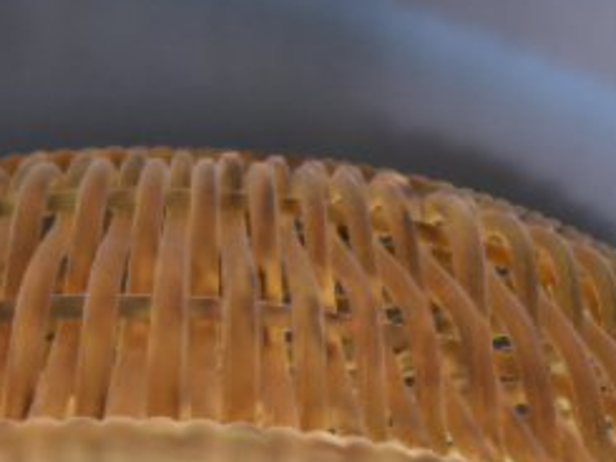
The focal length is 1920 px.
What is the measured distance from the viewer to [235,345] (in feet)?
0.55

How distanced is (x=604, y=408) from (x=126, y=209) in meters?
0.05

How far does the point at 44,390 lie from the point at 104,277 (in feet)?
0.06

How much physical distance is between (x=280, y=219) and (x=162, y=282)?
0.091 feet

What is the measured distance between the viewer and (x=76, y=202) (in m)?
0.20

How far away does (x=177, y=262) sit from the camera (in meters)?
0.18

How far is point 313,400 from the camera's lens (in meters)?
0.16

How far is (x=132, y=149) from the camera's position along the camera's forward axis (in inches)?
8.75

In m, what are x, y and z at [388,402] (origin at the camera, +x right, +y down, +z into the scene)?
(0.007, 0.015, 0.168)

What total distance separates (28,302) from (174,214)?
3.0 centimetres

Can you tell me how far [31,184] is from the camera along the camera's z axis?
198mm

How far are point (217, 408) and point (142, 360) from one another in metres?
0.01

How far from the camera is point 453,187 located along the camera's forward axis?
0.23m

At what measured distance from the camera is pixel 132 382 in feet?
0.53

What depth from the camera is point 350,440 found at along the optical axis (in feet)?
0.51

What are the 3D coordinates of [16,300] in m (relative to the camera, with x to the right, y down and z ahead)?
(-0.027, 0.006, 0.176)

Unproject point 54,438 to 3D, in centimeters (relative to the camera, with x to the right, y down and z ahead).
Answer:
(-2.0, 1.6, 15.1)

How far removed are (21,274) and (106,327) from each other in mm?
19
